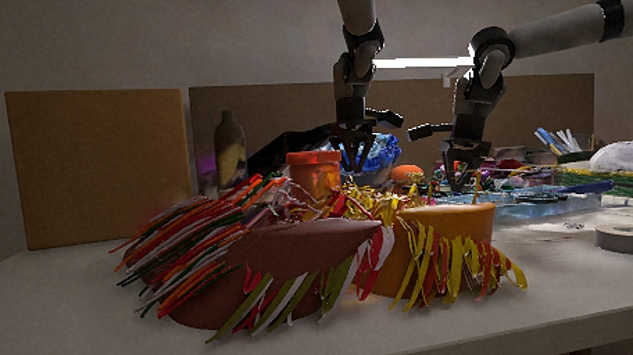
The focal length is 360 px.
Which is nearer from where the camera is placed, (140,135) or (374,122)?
(374,122)

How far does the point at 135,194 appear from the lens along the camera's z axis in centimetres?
75.2

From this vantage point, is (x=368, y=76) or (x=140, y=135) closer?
(x=368, y=76)

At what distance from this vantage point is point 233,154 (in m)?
0.85

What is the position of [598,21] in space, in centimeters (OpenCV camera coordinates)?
(42.3, -23.6, 56.1)

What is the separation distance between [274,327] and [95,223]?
0.58 metres

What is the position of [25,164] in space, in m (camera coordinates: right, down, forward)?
(-0.580, -0.027, 0.676)

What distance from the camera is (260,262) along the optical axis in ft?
1.22

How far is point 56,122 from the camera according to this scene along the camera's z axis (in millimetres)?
690

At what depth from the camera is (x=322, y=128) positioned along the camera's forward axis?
0.89 m

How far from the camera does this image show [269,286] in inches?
14.15

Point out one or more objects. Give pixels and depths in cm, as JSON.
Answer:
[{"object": "bottle", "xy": [235, 147], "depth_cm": 85.0}]

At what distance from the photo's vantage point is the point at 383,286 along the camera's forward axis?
413mm

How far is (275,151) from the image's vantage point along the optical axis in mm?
889

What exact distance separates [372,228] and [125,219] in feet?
1.94

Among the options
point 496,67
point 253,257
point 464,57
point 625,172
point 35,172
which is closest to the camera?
point 253,257

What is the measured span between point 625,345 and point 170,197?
6.167 ft

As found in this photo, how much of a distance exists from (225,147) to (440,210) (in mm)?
563
